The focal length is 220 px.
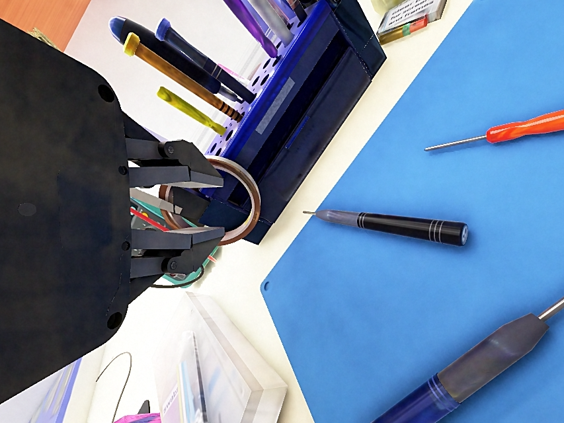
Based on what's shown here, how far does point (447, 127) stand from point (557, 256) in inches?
3.90

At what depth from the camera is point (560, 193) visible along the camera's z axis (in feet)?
0.297

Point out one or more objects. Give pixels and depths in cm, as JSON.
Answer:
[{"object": "blue precision screwdriver", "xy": [506, 338], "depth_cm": 8.0}, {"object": "orange-brown precision screwdriver", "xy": [139, 49], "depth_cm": 15.9}, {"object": "black precision screwdriver", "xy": [398, 223], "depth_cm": 13.1}, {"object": "small orange-red screwdriver", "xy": [512, 131], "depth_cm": 10.8}, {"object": "small purple screwdriver", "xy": [267, 43], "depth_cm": 18.7}, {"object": "brown tape roll", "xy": [223, 165], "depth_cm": 19.7}]

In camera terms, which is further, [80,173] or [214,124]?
[214,124]

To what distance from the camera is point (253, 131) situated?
20.7 cm

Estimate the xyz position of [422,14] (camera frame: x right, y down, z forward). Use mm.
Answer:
(137, -190, 201)

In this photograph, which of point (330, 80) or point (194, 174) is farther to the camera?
point (330, 80)

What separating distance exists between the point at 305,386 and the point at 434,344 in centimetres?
9.0

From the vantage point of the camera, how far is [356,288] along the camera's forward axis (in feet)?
0.487

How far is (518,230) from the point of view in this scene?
3.80 inches

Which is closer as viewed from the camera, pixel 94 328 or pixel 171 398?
pixel 94 328

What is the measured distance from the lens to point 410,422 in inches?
3.63

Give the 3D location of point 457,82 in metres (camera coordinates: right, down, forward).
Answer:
(0.132, -0.096, 0.152)

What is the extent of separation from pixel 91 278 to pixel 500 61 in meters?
0.241

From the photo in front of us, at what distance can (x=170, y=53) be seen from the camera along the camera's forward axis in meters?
0.190

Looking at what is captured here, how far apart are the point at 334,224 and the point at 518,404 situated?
134 mm

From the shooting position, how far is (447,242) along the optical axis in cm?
11.0

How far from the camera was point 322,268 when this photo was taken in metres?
0.177
